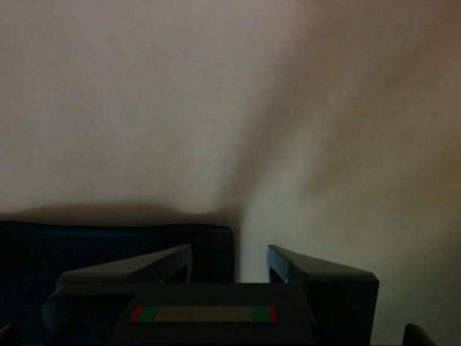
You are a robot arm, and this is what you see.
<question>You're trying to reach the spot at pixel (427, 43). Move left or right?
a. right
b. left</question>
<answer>a</answer>
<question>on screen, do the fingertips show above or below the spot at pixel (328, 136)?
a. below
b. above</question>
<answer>a</answer>
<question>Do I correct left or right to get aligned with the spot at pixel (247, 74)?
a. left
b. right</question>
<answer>b</answer>
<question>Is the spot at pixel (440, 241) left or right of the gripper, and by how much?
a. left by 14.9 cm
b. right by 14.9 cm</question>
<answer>b</answer>
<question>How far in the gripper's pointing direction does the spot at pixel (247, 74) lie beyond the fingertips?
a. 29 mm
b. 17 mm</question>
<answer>a</answer>
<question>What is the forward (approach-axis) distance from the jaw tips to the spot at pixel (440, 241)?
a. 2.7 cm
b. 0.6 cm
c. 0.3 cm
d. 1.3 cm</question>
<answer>a</answer>
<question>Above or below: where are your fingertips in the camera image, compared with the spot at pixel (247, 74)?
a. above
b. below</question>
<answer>b</answer>
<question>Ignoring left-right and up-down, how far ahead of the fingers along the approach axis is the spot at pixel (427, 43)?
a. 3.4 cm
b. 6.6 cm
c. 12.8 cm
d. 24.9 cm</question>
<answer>a</answer>
